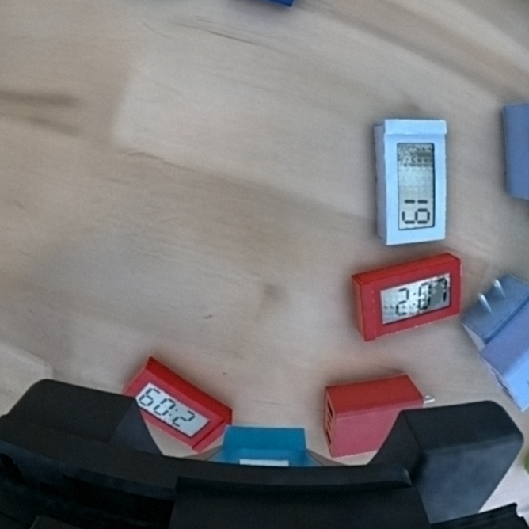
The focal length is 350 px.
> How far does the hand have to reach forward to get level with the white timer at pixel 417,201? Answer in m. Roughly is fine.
0.06 m in the pointing direction.
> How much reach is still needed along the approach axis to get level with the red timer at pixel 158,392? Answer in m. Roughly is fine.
Still 0.04 m.
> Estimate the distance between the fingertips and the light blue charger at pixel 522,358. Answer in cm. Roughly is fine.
Roughly 14 cm.
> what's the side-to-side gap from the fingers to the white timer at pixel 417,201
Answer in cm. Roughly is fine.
8 cm to the right to line up with the white timer at pixel 417,201.
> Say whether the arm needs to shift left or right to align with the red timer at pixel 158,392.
Pretty sure it's left.
